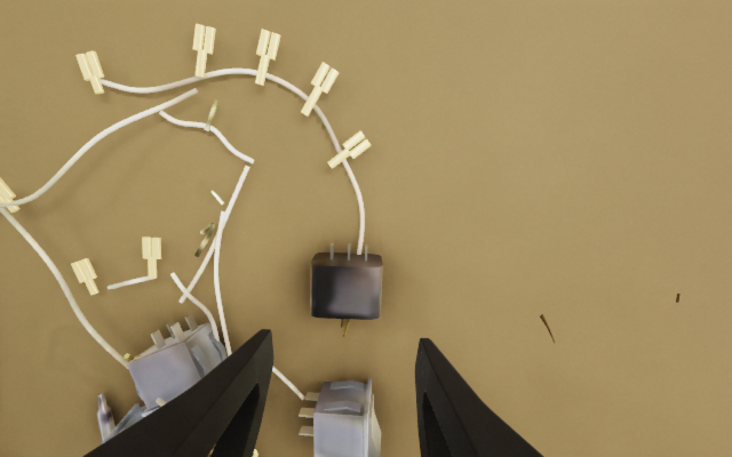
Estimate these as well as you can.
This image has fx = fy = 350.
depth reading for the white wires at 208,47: 0.13 meters
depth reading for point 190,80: 0.14 meters
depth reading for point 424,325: 0.16 meters
